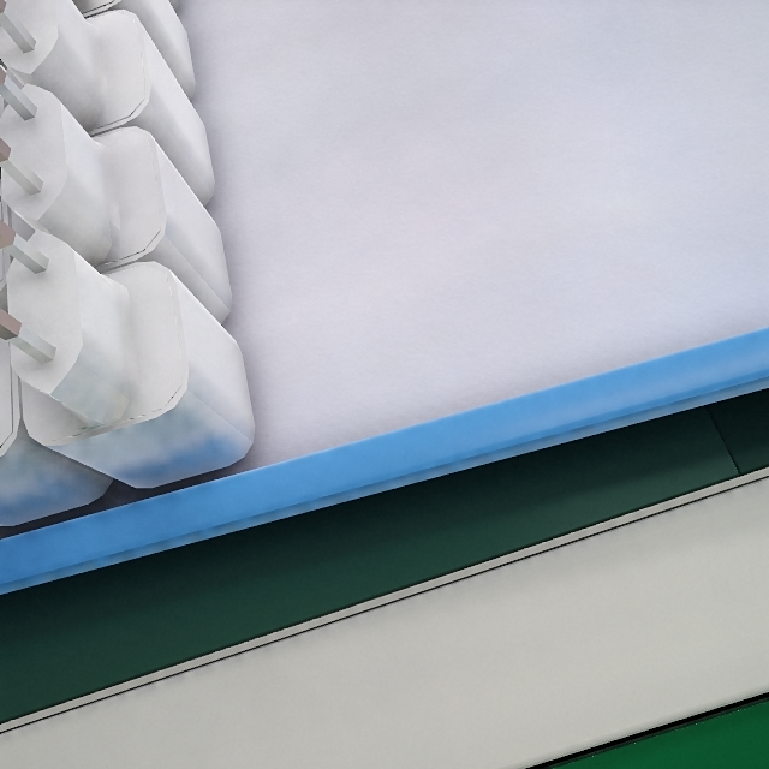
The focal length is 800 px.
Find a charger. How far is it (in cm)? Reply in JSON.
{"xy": [166, 370], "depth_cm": 15.6}
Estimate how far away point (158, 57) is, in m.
0.197
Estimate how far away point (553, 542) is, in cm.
17.8
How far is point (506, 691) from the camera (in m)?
0.169
